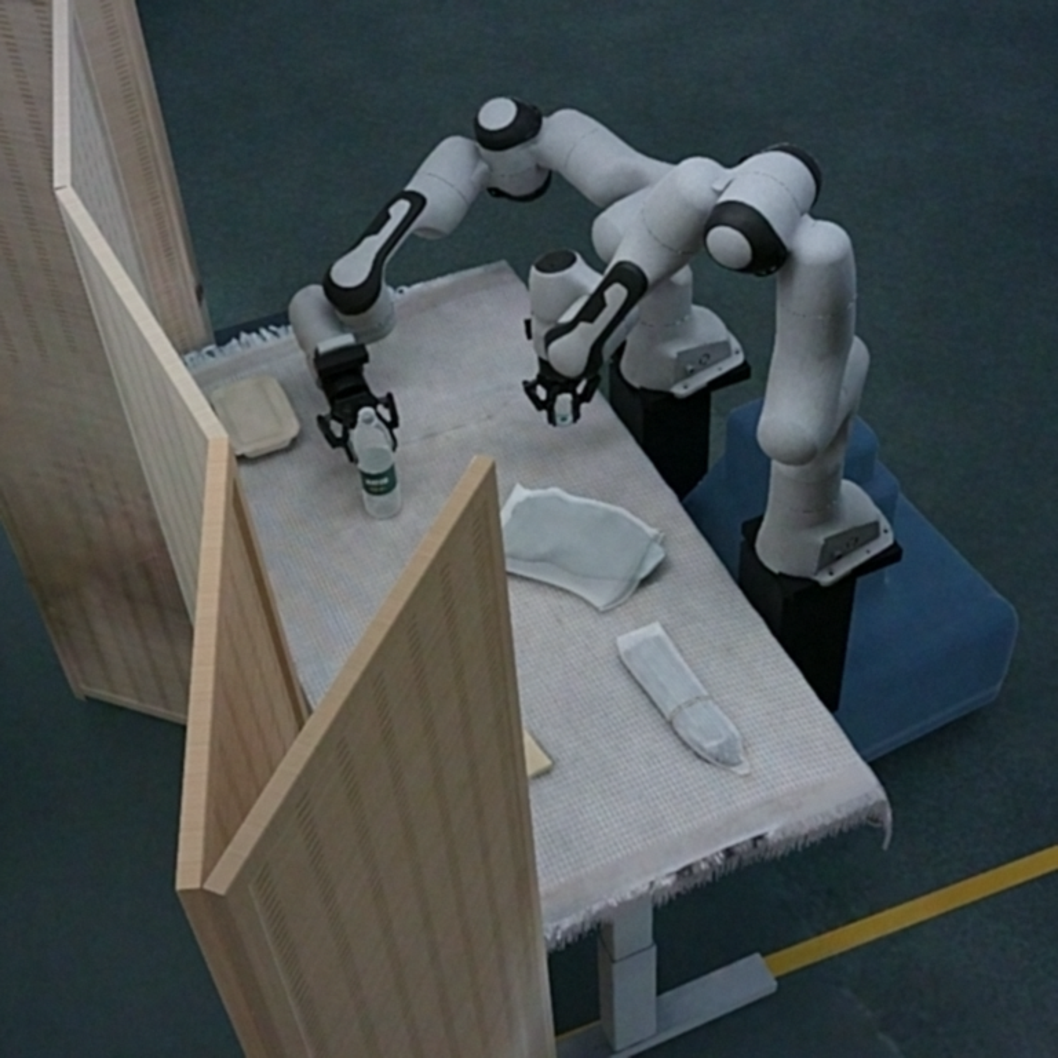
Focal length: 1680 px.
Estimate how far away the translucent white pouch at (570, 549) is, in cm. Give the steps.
Actual size ≈ 15.1 cm
Edges: (555, 585), (592, 500)
Apparent size = sqrt((592 - 555)^2 + (585 - 500)^2) = 93 px
Depth = focal length * actual size / apparent size = 1680 * 15.1 / 93 = 272.8 cm
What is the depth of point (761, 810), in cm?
242.9
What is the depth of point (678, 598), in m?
2.713
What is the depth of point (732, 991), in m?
2.987
